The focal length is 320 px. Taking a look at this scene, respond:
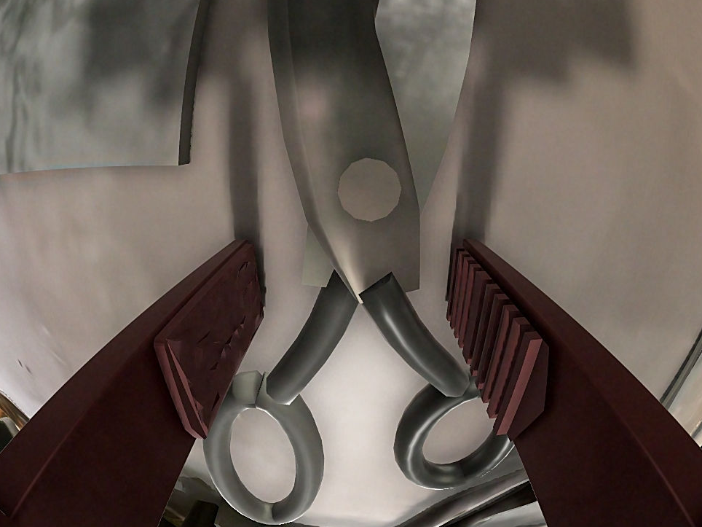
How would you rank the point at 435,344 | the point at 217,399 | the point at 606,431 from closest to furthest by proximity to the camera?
1. the point at 606,431
2. the point at 217,399
3. the point at 435,344

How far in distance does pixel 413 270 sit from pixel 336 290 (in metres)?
0.017

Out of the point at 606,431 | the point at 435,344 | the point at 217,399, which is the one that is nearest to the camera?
the point at 606,431

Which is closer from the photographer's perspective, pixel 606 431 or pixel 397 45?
pixel 606 431

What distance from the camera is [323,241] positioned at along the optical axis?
0.064 m

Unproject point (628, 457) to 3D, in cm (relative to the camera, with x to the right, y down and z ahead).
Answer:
(2.6, 1.9, 1.8)

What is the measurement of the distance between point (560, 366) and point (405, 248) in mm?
41

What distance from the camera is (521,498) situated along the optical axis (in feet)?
0.402

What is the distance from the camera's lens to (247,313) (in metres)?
0.071

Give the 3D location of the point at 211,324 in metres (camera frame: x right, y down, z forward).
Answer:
(-0.025, 0.011, 0.052)

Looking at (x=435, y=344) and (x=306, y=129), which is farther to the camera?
(x=435, y=344)

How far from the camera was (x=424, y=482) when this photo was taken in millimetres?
96

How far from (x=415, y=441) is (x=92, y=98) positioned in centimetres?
13.6

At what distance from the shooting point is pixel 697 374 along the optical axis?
0.100 metres

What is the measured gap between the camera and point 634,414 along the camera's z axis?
2.1 cm

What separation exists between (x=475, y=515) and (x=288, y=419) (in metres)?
0.144

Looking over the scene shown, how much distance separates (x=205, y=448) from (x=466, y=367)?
88mm

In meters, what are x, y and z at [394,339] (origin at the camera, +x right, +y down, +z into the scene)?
(0.010, 0.017, 0.071)

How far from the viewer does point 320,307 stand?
73 mm

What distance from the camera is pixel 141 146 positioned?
2.51 inches

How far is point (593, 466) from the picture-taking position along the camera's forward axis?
0.075 ft

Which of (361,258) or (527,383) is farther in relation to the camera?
(361,258)

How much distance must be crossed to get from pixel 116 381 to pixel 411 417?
80 mm
